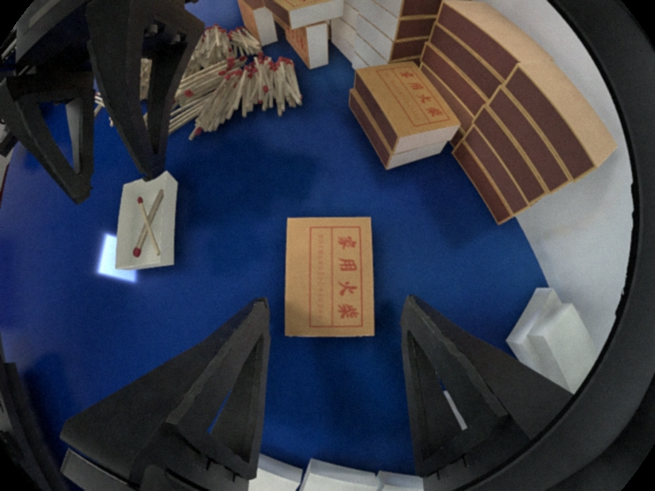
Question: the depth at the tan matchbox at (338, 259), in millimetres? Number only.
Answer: 108

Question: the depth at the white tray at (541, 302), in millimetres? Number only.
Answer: 104

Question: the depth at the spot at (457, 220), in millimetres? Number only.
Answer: 127

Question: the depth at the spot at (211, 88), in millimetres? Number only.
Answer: 148

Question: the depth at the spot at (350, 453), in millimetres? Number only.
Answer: 101

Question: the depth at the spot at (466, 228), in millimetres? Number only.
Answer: 126

